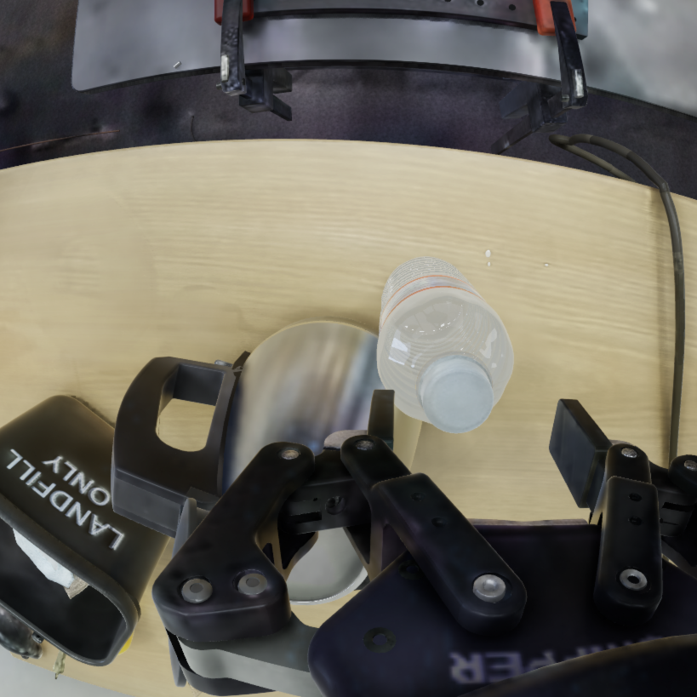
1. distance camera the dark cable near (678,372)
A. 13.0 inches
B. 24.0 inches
A. 13.0 inches
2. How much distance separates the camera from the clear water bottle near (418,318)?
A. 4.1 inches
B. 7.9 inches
B. 7.9 inches
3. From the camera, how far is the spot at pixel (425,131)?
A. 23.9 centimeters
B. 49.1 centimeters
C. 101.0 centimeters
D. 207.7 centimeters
C. 101.0 centimeters
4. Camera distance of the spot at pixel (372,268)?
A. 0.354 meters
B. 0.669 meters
A. 0.354 meters
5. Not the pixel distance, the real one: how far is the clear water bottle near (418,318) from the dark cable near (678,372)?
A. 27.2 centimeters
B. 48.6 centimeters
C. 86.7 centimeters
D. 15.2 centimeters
A. 27.2 centimeters
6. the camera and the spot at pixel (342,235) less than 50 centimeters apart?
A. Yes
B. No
A. Yes
